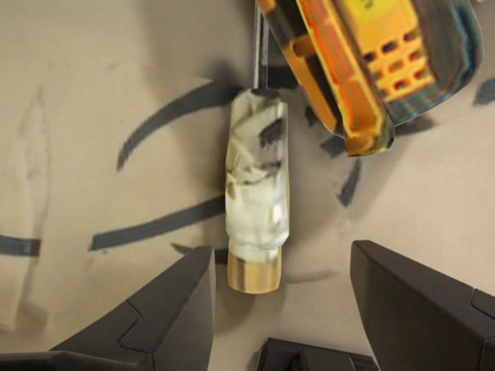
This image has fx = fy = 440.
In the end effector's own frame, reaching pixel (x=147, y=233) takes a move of 0.06 m to the left, 0.04 m down and 0.11 m forward.
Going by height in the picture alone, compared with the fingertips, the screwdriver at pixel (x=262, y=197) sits higher.
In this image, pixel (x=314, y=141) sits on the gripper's right.
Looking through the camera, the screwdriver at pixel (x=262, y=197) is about 0.19 m away.
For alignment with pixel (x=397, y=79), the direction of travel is right.
